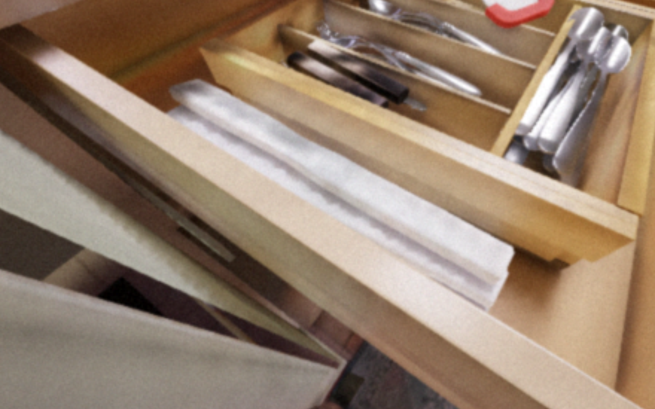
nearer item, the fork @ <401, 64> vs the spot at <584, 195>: The spot at <584, 195>.
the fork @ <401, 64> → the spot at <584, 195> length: 0.195 metres.
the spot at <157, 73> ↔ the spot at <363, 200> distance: 0.318 metres.
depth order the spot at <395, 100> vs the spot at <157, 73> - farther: The spot at <157, 73>.
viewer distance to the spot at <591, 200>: 0.127 metres.
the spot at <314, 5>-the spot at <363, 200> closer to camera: The spot at <363, 200>.
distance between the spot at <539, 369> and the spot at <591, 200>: 0.120 metres.
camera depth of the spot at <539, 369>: 0.063 metres.
